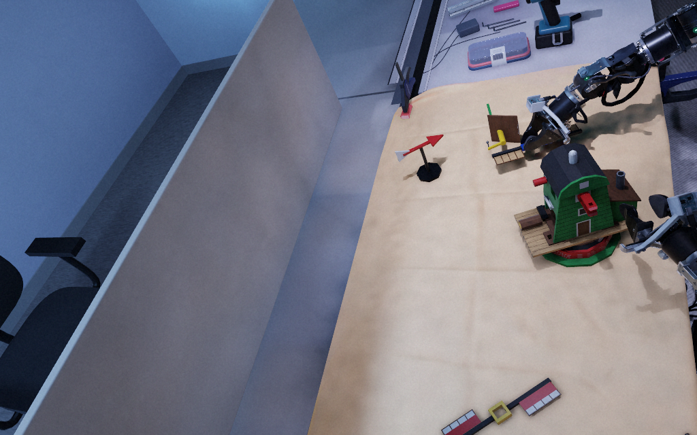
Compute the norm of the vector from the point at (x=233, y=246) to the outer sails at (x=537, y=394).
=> 68.6cm
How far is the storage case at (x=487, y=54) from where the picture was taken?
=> 152.6cm
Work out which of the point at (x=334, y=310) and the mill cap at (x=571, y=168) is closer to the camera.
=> the mill cap at (x=571, y=168)
